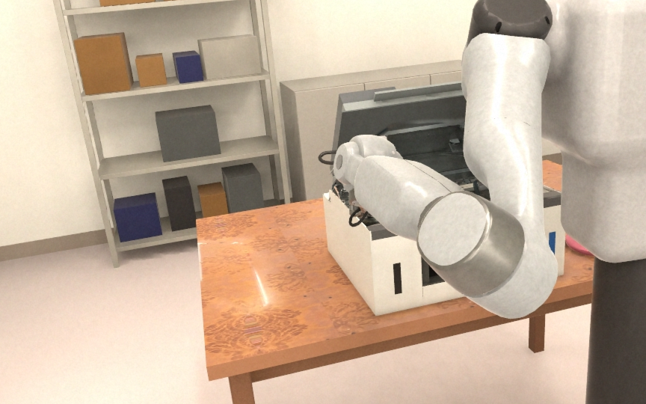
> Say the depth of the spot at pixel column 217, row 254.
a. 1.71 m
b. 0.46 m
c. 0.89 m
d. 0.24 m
a
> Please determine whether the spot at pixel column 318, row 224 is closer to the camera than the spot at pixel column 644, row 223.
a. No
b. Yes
a
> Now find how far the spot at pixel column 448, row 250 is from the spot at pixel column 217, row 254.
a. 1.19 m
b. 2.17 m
a
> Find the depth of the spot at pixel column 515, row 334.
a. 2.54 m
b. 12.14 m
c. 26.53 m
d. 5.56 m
a
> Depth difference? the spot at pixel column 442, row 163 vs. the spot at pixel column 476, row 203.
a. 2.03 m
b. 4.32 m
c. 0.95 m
c
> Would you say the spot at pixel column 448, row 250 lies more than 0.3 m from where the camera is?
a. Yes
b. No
a
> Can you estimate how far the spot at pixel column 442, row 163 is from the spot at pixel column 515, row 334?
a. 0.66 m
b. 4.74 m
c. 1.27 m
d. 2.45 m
c
